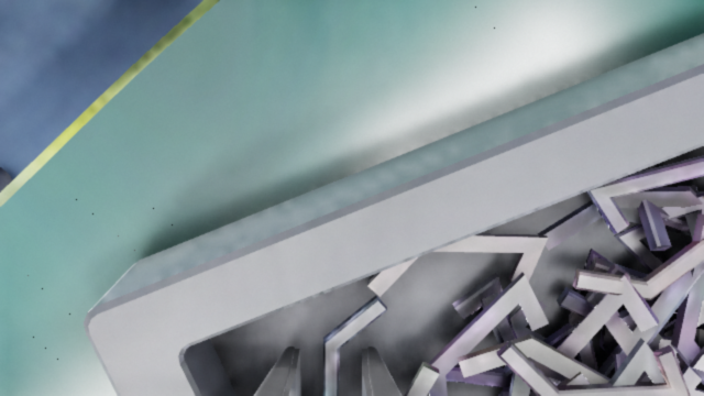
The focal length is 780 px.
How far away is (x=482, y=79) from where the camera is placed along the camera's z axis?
16.3 cm

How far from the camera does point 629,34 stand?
0.161m

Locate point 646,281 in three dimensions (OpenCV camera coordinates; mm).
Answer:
(55, 15, 145)

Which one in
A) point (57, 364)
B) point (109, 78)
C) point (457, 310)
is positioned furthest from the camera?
point (109, 78)

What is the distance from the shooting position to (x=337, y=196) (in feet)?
0.489

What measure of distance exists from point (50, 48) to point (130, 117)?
0.809 metres

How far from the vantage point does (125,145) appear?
16.6cm

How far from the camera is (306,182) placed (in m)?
0.167

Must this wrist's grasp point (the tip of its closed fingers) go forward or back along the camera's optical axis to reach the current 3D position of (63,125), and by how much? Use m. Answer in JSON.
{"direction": "forward", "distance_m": 0.756}

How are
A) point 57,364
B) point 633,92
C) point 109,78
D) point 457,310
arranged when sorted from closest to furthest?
1. point 633,92
2. point 457,310
3. point 57,364
4. point 109,78

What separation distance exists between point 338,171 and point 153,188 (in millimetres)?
40

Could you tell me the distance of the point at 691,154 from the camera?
0.152 meters

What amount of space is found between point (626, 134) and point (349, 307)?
0.208 feet

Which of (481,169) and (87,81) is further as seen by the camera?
(87,81)

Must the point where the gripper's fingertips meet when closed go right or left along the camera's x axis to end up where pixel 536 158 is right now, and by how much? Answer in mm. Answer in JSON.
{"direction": "right", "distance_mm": 36}

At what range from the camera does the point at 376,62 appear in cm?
16.2

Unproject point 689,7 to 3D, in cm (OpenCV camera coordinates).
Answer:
(6.9, -3.9, 16.0)

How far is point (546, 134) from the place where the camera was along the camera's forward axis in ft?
0.436

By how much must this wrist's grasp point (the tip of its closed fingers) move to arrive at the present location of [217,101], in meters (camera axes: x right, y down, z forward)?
(-0.024, -0.057, 0.003)

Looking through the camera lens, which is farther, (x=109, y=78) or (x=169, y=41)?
(x=109, y=78)

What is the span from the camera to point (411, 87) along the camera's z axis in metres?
0.163

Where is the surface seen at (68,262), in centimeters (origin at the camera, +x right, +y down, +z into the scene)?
(-6.2, 1.4, 17.1)

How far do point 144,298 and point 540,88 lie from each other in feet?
0.296

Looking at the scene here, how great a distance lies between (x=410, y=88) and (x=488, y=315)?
50 millimetres

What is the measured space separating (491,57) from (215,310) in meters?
0.076

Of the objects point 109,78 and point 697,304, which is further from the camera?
point 109,78

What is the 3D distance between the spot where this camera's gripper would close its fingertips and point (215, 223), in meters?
0.041
